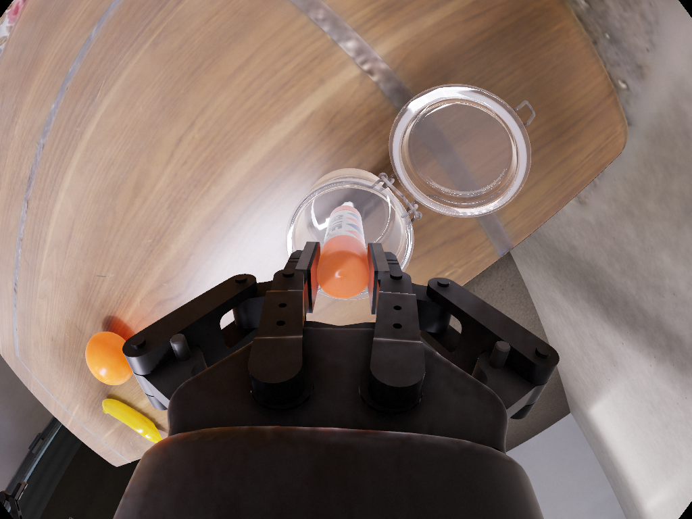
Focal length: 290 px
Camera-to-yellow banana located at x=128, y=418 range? Approx. 369 mm.
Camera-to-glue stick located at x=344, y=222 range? Approx. 185 mm.
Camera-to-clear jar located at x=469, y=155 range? Approx. 150 mm.
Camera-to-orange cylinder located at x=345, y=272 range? Approx. 143 mm.
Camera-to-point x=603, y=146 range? Approx. 207 mm.
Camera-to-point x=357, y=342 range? Approx. 78 mm.
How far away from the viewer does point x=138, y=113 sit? Approx. 206 mm.
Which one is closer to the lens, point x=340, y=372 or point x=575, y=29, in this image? Point x=340, y=372.
